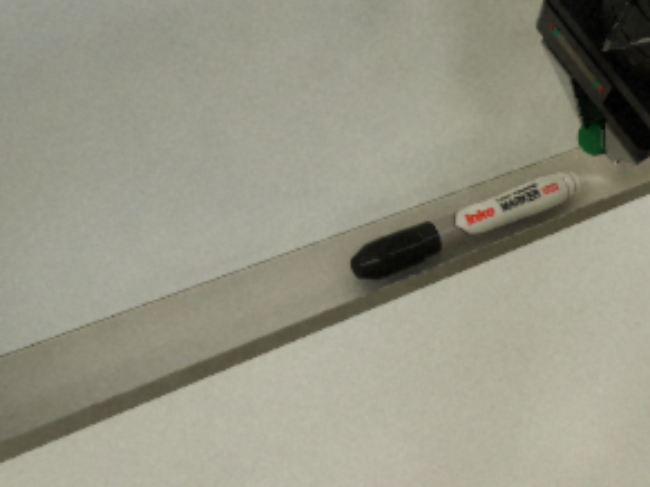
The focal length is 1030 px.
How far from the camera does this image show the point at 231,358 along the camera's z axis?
0.447 m

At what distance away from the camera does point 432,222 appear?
0.500 meters

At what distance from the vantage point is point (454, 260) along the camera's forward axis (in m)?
0.488

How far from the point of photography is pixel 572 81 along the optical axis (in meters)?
0.396

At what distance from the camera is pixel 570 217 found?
522mm

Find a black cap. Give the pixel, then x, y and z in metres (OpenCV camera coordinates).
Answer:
(394, 253), at (0.033, 0.004, 0.484)

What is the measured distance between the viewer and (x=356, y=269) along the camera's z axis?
0.486m

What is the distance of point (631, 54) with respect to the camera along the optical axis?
0.353 meters

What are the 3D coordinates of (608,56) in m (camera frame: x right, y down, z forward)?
(0.103, -0.068, 0.363)

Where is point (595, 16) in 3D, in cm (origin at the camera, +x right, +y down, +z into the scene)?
(10.0, -8.4, 36.9)

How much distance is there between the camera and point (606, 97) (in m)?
0.374

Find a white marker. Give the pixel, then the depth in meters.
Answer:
[548,186], 0.527 meters
